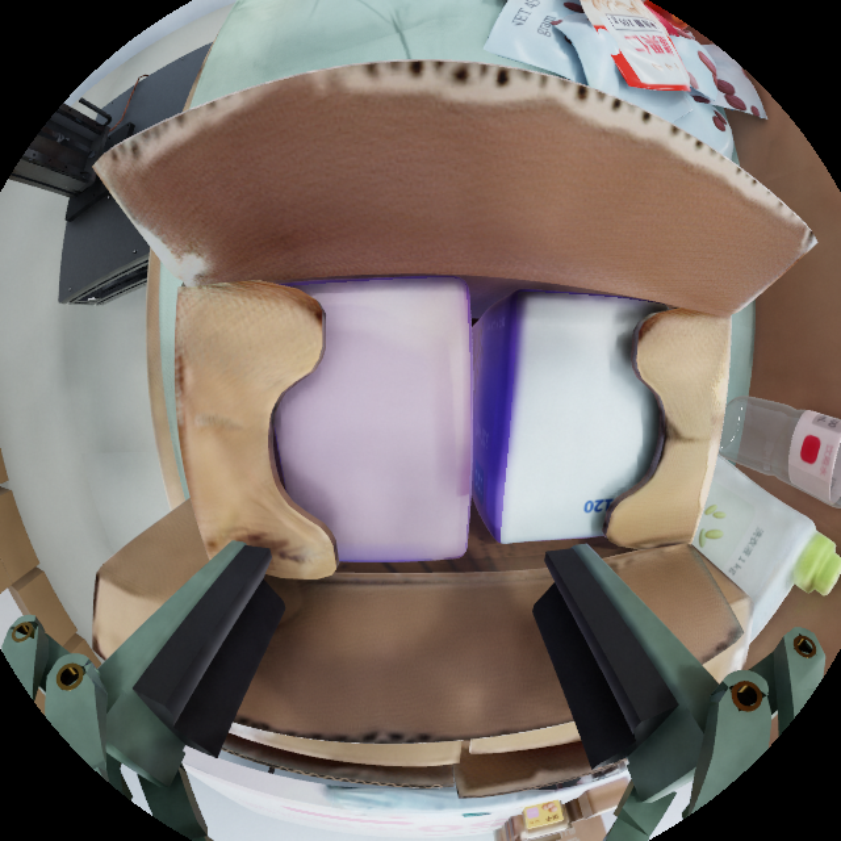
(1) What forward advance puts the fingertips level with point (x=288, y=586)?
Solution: 1.4 cm
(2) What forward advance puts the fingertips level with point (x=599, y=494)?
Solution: 3.5 cm
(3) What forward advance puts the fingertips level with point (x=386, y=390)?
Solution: 2.4 cm
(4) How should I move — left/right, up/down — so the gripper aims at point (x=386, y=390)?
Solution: 0.7 cm to the left / 4.5 cm up
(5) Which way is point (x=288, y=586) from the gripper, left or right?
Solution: Left
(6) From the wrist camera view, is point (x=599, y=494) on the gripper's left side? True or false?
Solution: False
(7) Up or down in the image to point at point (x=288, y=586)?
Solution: Down
